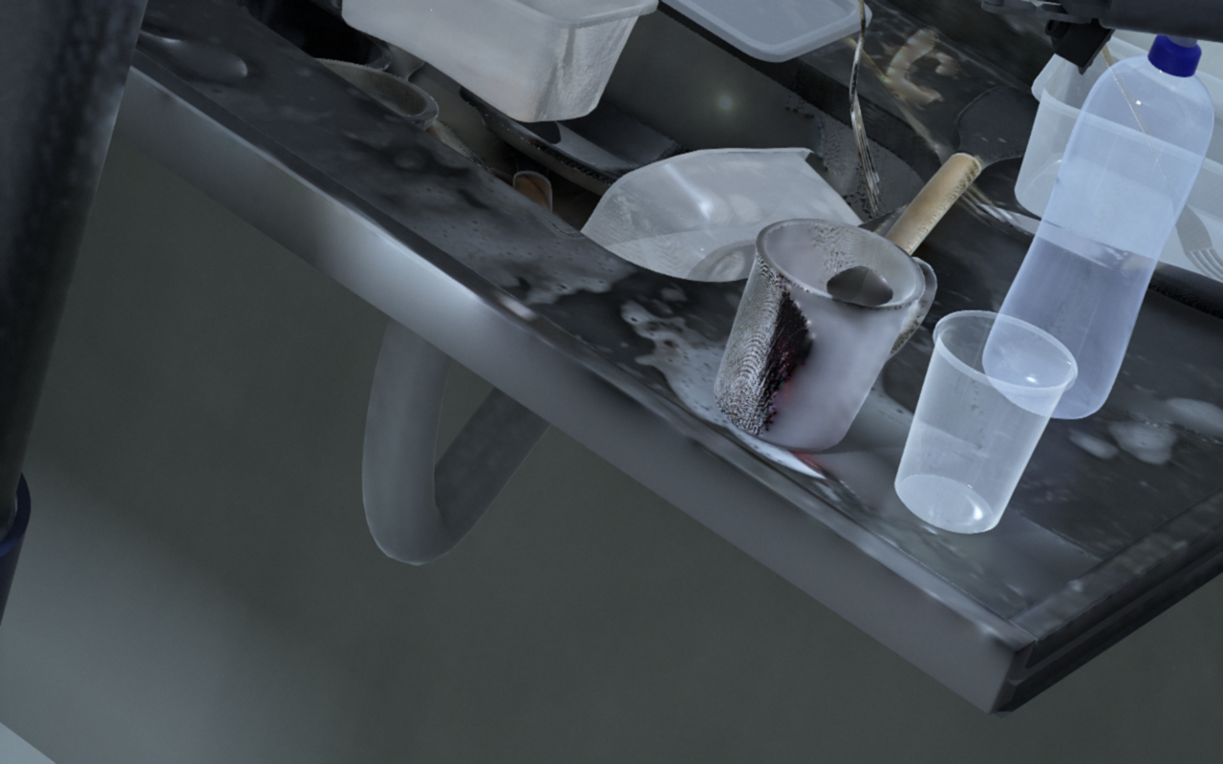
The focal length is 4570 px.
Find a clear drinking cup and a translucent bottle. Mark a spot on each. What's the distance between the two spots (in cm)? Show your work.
Clear drinking cup: at (1014, 361), depth ≈ 230.8 cm
Translucent bottle: at (1094, 252), depth ≈ 236.8 cm
Gap across the image ≈ 7.4 cm
Depth gap = 236.8 - 230.8 = 6.0 cm
Total distance = sqrt(gap across the image^2 + depth gap^2) = sqrt(7.4^2 + 6.0^2) = 9.5 cm
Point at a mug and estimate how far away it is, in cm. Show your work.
Location: (780, 381)
Opposite edges: (793, 449), (857, 226)
Apparent span = sqrt((857 - 793)^2 + (449 - 226)^2) = 232 px
Real span ≈ 11.9 cm
Distance = focal length * real span / apparent span = 4570 * 11.9 / 232 = 234.4 cm
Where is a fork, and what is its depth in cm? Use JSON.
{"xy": [868, 173], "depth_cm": 227.8}
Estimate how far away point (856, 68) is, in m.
2.250
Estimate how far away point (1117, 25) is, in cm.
220.5
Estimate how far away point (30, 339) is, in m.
2.216
